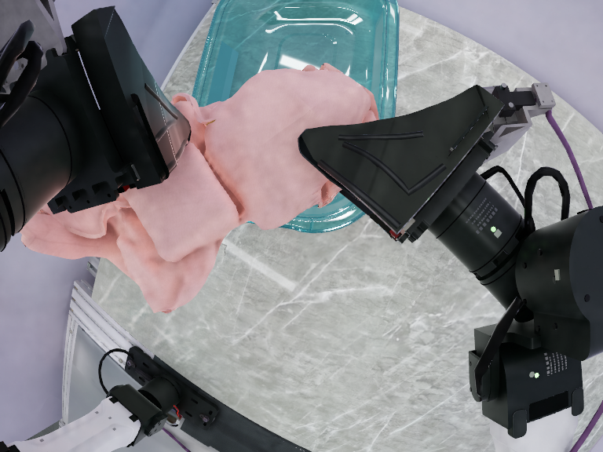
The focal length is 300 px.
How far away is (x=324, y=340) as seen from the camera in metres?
0.406

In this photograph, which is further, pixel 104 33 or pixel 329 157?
pixel 329 157

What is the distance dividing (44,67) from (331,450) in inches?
22.84

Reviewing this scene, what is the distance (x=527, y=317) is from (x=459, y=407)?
0.313 meters

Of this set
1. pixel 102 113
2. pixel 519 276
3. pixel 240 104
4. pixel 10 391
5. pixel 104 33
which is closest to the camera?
pixel 104 33

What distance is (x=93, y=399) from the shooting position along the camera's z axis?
0.509 metres

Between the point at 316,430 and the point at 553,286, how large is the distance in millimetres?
440

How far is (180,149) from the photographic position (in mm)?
178

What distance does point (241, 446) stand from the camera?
0.435 metres

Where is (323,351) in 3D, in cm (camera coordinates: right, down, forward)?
(3.2, 18.0, 40.7)

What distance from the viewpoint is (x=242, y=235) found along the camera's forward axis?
1.396 ft

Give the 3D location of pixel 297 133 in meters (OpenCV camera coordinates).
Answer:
(-0.003, -0.070, 0.222)

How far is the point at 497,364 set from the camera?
0.524 ft

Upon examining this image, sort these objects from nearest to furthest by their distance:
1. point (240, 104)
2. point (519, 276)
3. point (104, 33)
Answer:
point (104, 33) < point (519, 276) < point (240, 104)

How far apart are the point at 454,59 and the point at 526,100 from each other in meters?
0.251

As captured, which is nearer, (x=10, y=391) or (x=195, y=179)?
(x=195, y=179)

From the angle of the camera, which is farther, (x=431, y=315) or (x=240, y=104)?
(x=431, y=315)

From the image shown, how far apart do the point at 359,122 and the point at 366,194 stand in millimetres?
109

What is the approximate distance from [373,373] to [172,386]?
0.336m

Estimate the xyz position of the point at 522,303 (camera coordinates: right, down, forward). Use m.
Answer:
(0.125, 0.044, 0.135)

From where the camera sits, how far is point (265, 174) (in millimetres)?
225

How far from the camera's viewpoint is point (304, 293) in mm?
410

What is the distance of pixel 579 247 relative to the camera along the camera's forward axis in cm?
9.3
